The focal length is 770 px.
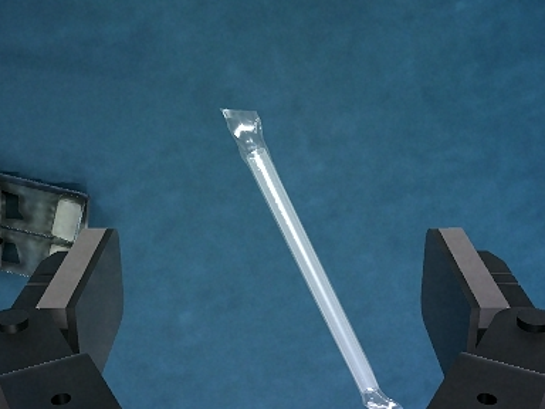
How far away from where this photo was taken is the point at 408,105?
0.436 m

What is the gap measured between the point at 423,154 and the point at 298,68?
0.291 ft

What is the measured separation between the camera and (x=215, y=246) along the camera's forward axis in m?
0.467

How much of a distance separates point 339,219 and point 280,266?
4.7 centimetres

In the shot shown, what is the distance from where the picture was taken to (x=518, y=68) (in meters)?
0.428

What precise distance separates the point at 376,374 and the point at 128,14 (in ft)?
0.897

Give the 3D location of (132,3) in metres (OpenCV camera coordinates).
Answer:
(-0.075, -0.108, 0.413)

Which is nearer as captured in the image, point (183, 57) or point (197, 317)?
point (183, 57)

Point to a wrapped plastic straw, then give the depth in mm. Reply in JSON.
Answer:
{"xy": [348, 345], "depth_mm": 479}

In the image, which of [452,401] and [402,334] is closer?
[452,401]

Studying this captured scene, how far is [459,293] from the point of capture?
0.137m

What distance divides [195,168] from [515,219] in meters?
0.195

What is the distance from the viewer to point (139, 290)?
478 mm

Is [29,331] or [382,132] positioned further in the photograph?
[382,132]

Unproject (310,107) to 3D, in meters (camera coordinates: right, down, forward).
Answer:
(0.021, -0.055, 0.435)

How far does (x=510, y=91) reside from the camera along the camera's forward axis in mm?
433

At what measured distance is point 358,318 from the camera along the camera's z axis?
487 mm

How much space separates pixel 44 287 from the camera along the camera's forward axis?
5.66 inches
